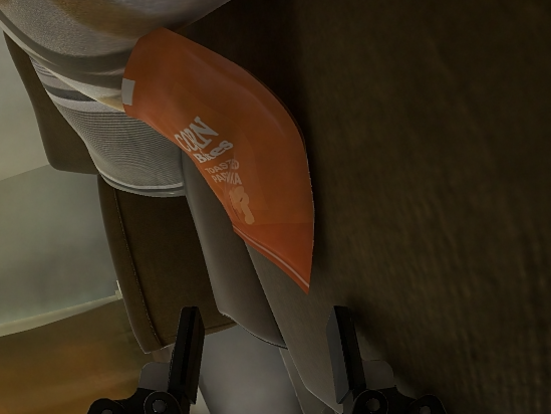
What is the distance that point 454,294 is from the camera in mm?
65

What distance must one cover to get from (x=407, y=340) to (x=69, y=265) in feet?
4.656

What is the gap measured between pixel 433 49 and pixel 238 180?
0.115 meters

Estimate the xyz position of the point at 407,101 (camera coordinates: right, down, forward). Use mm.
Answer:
(32, -26, 64)

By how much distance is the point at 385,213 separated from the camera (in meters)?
0.084

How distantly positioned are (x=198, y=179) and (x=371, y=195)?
41.1 cm

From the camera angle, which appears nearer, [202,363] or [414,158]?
[414,158]

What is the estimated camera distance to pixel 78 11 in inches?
2.44

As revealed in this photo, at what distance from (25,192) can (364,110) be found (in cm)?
164.5

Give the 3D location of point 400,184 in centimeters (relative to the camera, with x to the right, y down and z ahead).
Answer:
(3.4, -0.6, 7.5)

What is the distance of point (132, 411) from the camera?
0.076m

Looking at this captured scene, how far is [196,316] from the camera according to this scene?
0.359ft

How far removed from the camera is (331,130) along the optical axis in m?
0.097

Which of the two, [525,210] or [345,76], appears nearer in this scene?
[525,210]

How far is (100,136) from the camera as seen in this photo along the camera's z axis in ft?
1.502

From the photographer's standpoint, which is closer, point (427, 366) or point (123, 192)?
point (427, 366)

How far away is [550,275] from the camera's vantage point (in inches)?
1.56
